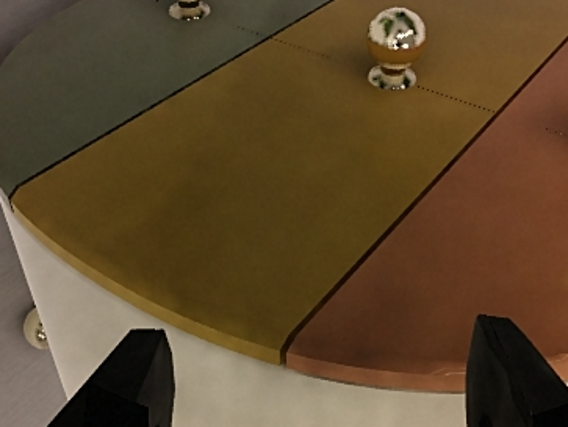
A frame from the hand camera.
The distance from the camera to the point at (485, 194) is eighteen centimetres.
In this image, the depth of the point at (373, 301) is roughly fifteen centimetres.
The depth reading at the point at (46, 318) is twenty-one centimetres.
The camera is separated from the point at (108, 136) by twenty centimetres.
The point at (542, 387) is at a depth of nine centimetres.
